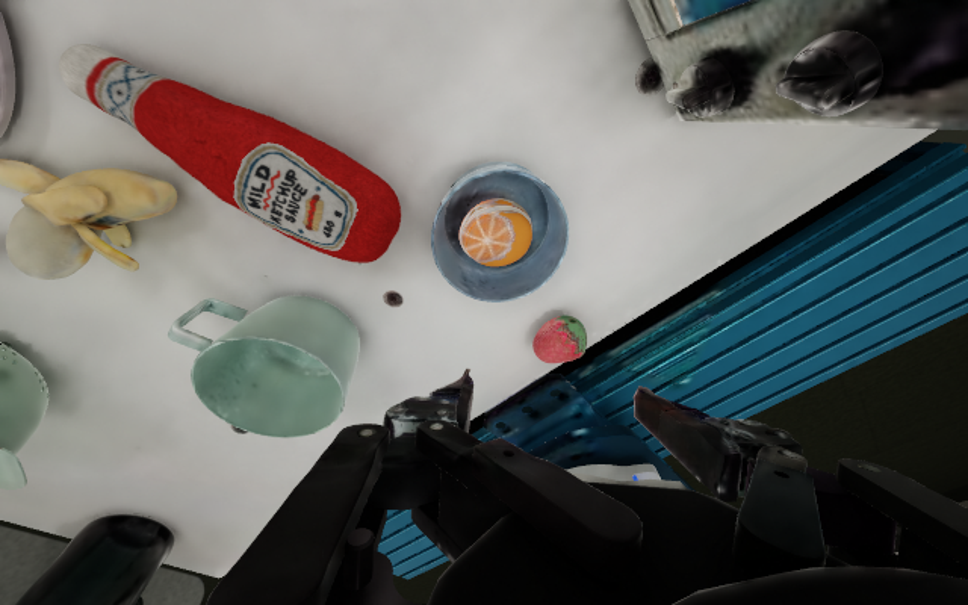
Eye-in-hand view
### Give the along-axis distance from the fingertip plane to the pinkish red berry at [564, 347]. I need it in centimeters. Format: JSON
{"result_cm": 15.2}

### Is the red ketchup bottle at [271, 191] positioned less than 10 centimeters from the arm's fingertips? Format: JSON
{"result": false}

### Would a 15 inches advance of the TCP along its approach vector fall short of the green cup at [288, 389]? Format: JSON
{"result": false}

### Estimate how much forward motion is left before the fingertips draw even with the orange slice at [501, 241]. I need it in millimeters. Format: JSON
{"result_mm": 89}

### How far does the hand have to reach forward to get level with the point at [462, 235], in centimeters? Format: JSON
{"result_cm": 8.9}

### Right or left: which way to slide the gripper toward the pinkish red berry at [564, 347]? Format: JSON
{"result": "right"}

